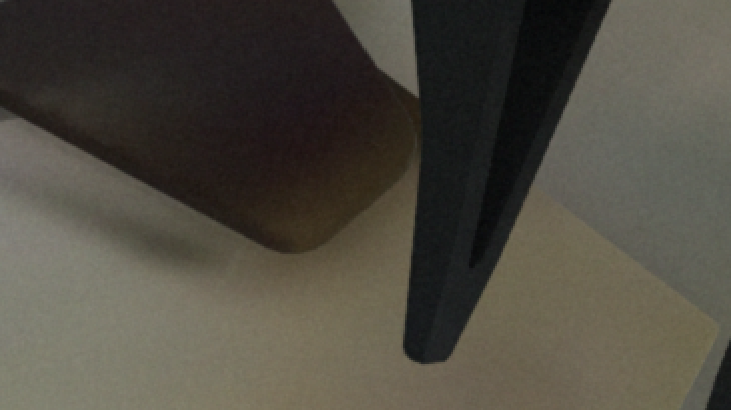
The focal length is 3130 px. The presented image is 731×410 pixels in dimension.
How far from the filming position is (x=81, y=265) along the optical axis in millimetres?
493

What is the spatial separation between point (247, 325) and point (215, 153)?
0.030 metres

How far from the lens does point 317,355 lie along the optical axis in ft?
1.586

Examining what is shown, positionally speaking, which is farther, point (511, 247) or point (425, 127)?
point (511, 247)

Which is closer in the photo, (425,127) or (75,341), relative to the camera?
(425,127)

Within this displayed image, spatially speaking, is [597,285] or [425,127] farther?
[597,285]

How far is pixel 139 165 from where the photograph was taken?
49.8cm

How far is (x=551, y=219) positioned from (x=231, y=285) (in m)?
0.052

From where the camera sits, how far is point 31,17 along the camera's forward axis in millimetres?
514

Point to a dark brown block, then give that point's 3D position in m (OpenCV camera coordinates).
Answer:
(163, 29), at (-0.033, -0.029, 0.513)

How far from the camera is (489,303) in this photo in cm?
48.9

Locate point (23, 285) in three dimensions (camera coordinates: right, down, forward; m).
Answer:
(-0.054, 0.013, 0.491)

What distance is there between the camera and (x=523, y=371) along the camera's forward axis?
48.2 cm

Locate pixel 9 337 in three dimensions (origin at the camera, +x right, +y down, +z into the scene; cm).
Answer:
(-5.5, 2.0, 48.6)

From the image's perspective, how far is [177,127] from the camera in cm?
50.1

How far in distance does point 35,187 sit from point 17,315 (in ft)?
0.081

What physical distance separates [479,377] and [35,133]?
85mm

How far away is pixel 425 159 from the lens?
0.428 m
